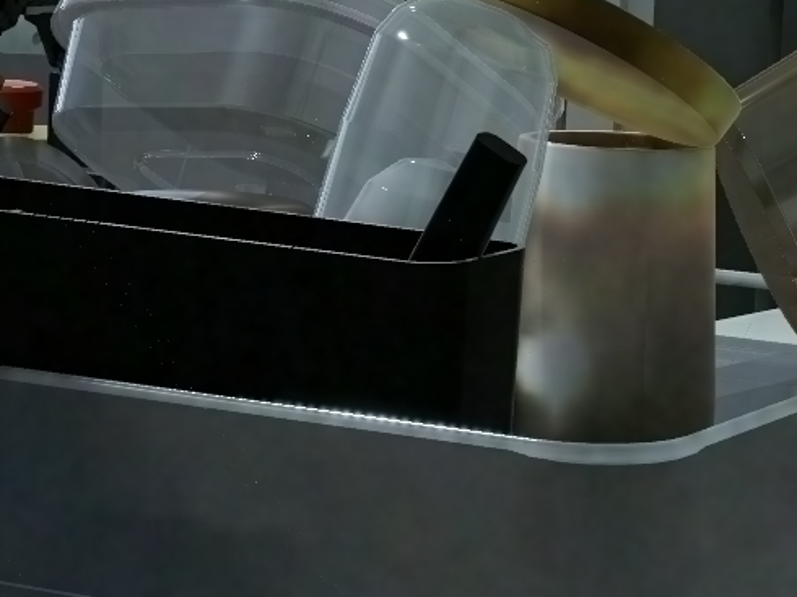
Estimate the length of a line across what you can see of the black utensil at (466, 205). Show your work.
Physical size ≈ 1.6 cm
Endpoints: (444, 193), (497, 221)
Apparent size = √((497 − 444)² + (221 − 193)²) = 60 px
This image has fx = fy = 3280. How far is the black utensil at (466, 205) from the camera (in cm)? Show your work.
Distance from the camera = focal length × physical size ÷ apparent size = 3280 × 1.6 ÷ 60 = 87.5 cm
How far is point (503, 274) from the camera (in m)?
0.860
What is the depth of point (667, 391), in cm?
99.1
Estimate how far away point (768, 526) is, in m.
0.882
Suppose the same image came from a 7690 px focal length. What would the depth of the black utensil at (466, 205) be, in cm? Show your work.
Distance from the camera = focal length × physical size ÷ apparent size = 7690 × 1.6 ÷ 60 = 205.1 cm
